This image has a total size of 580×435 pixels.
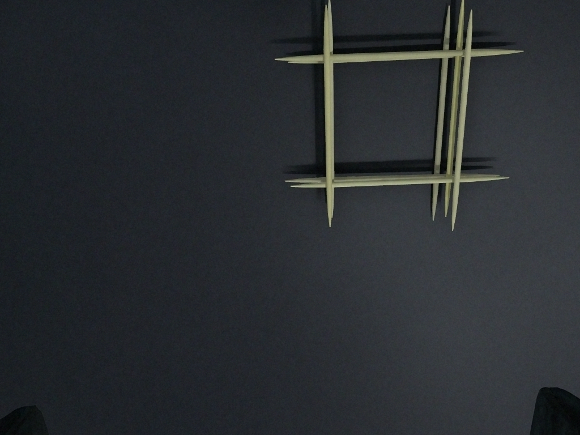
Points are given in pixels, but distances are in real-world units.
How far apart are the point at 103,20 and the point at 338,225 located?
3.45 inches

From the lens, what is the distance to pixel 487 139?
0.175 meters

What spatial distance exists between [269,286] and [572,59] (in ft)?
0.358

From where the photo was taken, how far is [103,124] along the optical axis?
0.174 metres

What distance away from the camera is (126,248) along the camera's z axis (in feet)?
0.629

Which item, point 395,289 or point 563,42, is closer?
point 563,42

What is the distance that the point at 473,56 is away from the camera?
161 mm

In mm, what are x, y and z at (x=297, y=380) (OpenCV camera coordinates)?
(3, 57, 215)

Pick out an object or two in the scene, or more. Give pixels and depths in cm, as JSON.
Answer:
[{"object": "toothpick", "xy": [439, 131], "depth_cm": 17.2}]

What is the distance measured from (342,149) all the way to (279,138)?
0.018 meters

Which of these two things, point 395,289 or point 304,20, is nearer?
point 304,20

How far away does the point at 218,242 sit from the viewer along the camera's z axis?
7.50 inches

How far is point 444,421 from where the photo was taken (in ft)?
0.731

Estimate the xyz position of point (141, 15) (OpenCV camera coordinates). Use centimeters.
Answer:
(-3.9, -5.3, 16.0)

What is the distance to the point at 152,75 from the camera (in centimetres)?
16.7

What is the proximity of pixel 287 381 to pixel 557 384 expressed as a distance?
0.308 ft

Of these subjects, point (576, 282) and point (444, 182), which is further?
point (576, 282)

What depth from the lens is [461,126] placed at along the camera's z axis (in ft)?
0.539
